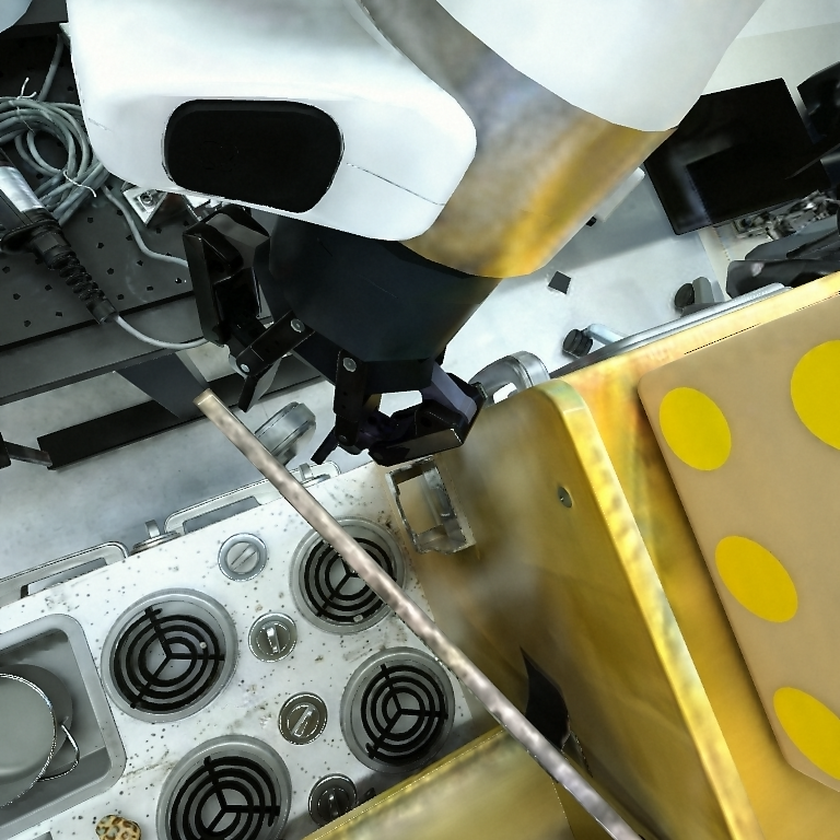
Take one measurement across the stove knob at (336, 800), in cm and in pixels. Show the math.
True span ≈ 3.6 cm
Edges: (317, 810), (348, 794)
Apparent span = sqrt((348 - 317)^2 + (810 - 794)^2) = 35 px
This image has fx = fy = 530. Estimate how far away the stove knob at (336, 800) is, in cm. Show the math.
Depth = focal length * true span / apparent span = 530 * 3.6 / 35 = 54.5 cm
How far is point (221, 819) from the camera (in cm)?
55.1
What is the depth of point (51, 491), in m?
1.061
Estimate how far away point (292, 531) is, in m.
0.615
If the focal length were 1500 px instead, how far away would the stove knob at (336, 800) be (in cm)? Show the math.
Depth = focal length * true span / apparent span = 1500 * 3.6 / 35 = 154.3 cm
